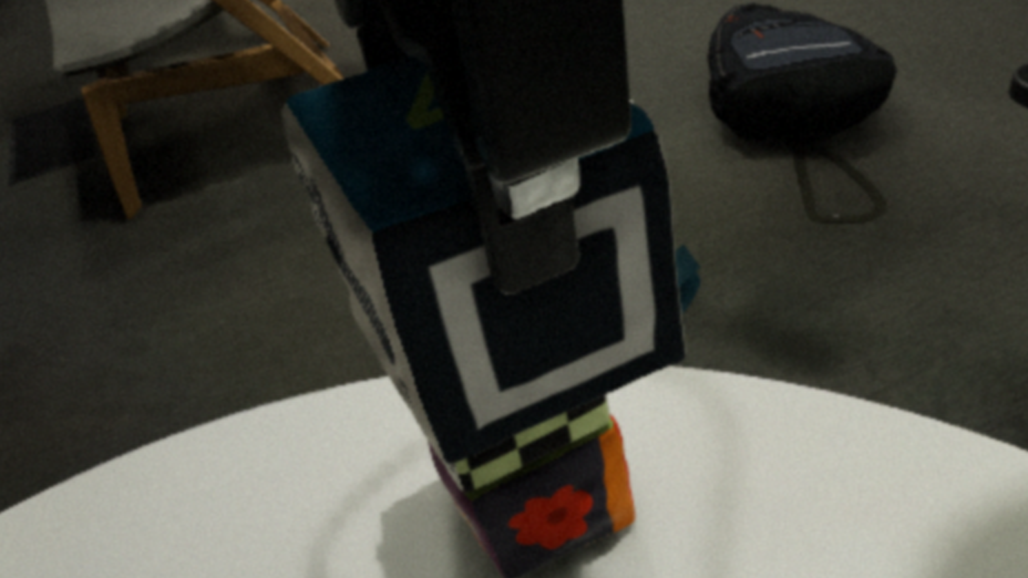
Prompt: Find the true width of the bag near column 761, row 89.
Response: About 1.3 feet

